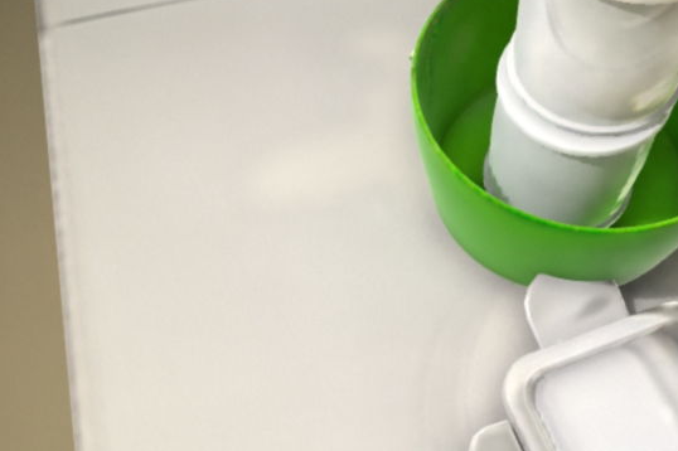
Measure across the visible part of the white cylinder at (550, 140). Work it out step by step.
Real span ≈ 4.5 cm
Edges: (493, 119), (637, 174)
Span in the image = √((637 - 493)² + (174 - 119)²) = 154 px
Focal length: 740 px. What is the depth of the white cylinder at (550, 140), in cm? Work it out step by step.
Distance from the camera = focal length × real span / span in the image = 740 × 4.5 / 154 = 21.6 cm
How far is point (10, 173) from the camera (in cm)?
116.2
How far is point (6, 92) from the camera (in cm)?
122.6
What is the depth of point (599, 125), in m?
0.192
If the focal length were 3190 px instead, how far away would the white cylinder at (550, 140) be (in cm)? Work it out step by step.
Distance from the camera = focal length × real span / span in the image = 3190 × 4.5 / 154 = 93.2 cm
